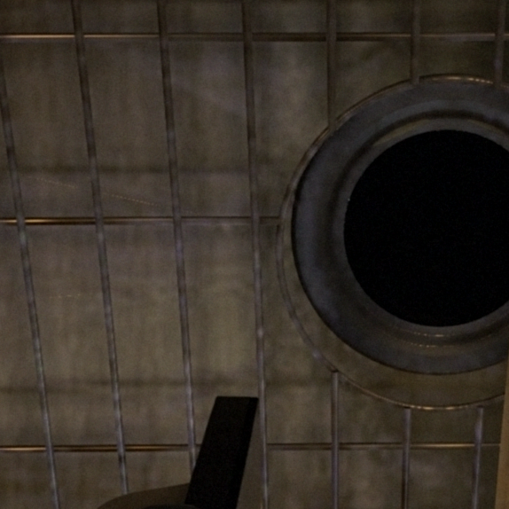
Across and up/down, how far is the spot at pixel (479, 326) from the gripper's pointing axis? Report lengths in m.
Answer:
0.03 right, then 0.06 down
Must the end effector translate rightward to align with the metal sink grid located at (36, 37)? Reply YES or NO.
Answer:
NO
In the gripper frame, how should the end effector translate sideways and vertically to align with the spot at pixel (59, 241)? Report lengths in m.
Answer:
0.13 left, then 0.02 down
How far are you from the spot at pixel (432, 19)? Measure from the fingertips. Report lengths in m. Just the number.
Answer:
0.21
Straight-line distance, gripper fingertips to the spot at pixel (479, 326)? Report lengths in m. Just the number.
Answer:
0.21
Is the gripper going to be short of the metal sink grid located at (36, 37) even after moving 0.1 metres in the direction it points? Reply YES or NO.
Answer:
YES
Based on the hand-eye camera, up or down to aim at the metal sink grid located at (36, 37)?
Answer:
up
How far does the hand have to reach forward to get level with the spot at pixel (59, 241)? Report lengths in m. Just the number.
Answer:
0.20
